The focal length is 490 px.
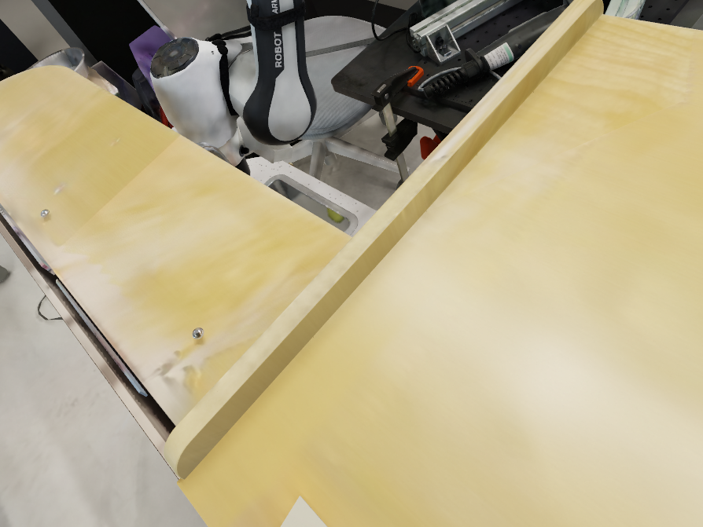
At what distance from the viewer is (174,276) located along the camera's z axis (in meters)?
0.345

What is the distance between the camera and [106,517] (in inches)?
52.03

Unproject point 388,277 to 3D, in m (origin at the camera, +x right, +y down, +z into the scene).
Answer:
(0.020, 0.008, 0.269)

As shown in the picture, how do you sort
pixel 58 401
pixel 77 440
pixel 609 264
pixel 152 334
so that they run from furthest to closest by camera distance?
pixel 58 401
pixel 77 440
pixel 152 334
pixel 609 264

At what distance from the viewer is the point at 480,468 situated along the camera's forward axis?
20.4 centimetres

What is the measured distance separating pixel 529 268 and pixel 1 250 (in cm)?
247.2

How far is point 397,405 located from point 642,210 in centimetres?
15.5

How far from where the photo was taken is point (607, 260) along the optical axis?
238 mm

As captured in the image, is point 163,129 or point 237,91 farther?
point 237,91

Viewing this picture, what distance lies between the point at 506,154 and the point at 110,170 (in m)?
0.340

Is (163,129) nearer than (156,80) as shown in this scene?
Yes

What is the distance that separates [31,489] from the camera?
1.437 metres

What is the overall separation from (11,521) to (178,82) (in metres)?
1.443

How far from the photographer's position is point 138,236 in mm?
379

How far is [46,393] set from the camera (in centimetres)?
162.0

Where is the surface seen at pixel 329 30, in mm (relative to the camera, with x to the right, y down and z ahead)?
(-65, -679, 1434)

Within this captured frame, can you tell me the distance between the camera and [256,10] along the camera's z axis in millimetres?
544

